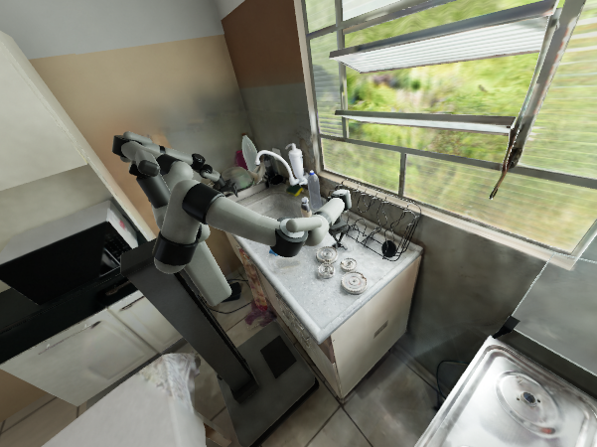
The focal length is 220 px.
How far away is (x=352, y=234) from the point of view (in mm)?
1043

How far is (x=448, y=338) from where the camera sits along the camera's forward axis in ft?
3.334

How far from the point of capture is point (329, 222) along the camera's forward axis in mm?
621

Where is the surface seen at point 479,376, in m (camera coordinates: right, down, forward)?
(0.497, 0.422, 0.623)

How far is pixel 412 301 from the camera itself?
1.101 m

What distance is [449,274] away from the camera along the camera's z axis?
0.850 meters

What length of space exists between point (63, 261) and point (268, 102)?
1.362 meters

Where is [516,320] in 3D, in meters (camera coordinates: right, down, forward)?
(0.587, 0.261, 0.610)

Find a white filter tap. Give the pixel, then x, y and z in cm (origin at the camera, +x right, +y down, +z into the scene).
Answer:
(298, 164), at (-0.4, -33.0, 122.2)

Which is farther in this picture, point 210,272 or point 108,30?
point 108,30

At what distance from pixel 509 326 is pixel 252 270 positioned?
1104 mm

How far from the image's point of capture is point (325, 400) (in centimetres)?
130.2

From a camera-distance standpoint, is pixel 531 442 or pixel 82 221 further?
pixel 82 221

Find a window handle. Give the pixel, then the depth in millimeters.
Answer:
(507,161), 553 millimeters

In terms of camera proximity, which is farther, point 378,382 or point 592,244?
point 378,382

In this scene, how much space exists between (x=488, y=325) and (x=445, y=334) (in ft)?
0.802

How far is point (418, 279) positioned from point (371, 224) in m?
0.315

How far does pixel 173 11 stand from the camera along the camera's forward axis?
3.967ft

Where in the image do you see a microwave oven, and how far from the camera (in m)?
(98, 234), 1.116 m

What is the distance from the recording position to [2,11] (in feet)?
2.996
